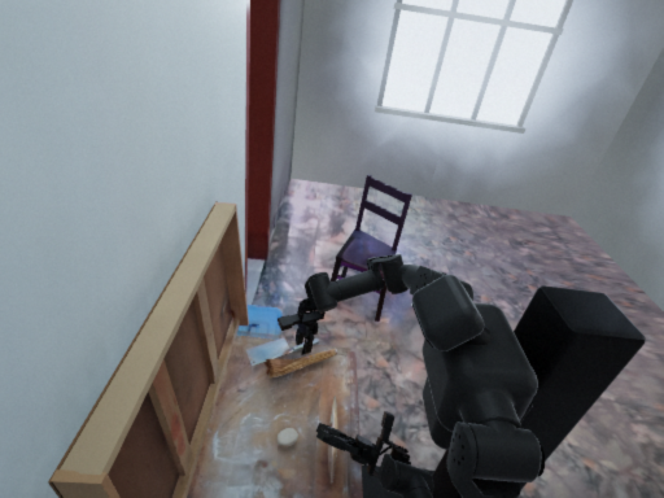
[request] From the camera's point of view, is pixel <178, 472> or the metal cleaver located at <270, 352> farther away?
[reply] metal cleaver located at <270, 352>
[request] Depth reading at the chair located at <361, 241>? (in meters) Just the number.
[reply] 2.77
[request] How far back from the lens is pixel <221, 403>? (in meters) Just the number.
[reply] 1.39
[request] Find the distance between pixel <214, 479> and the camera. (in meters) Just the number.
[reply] 1.18
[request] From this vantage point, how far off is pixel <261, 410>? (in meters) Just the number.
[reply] 1.39
